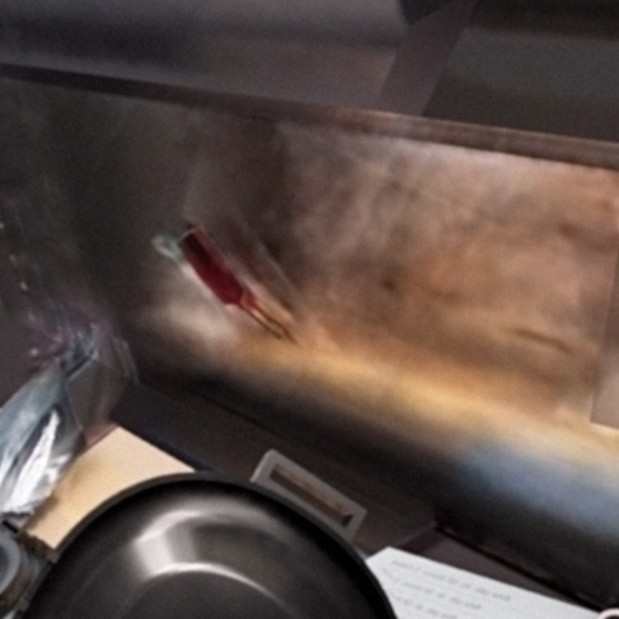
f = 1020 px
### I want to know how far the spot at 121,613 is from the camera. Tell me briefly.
Maybe 155 mm.

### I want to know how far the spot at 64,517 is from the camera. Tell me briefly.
Maybe 603 mm.

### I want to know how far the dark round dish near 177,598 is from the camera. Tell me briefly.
Maybe 157 mm.

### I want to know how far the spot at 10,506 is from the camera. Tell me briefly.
Maybe 590 mm.

